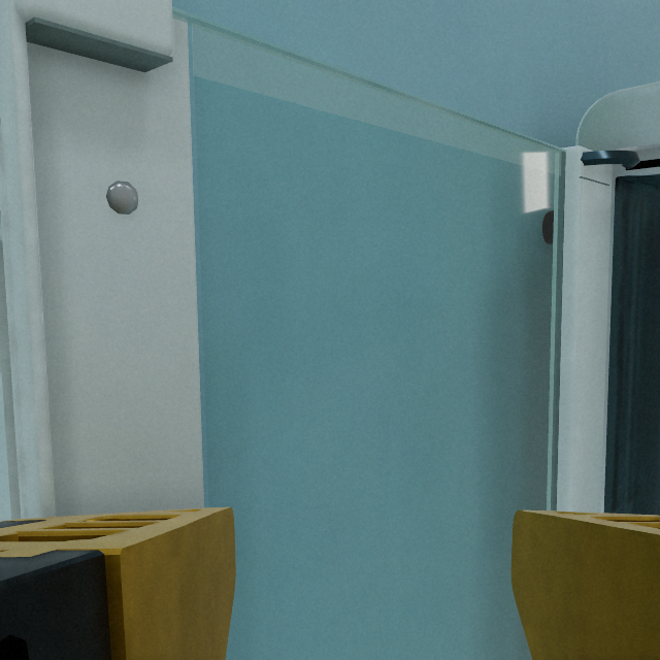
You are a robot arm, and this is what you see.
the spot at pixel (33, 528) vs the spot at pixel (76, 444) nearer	spot at pixel (33, 528)
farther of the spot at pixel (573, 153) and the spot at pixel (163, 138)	spot at pixel (573, 153)
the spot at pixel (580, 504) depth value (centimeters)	24.2
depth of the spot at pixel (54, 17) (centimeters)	7.9
